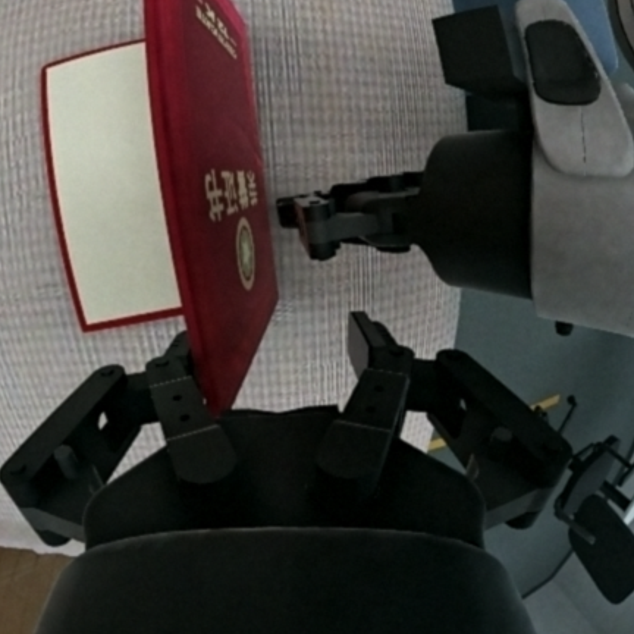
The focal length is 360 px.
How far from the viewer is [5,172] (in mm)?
185

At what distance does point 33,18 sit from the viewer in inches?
5.71

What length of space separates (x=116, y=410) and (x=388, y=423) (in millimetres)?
85

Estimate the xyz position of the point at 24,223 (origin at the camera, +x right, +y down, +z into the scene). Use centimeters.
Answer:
(-22.6, -7.1, 20.4)

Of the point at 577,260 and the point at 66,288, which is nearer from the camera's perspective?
the point at 577,260

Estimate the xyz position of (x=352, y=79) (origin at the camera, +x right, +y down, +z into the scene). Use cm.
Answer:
(3.3, -19.0, 24.4)

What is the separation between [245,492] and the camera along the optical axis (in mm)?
62

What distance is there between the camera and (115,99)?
0.193m

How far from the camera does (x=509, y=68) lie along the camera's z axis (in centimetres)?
8.1

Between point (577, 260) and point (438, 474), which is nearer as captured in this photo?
point (438, 474)

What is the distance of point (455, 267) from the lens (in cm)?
14.0

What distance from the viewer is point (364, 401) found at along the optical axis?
82 millimetres

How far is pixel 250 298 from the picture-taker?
0.185m

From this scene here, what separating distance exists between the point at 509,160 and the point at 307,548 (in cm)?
13.3

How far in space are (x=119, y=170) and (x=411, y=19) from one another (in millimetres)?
283

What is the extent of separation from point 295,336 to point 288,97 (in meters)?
0.195
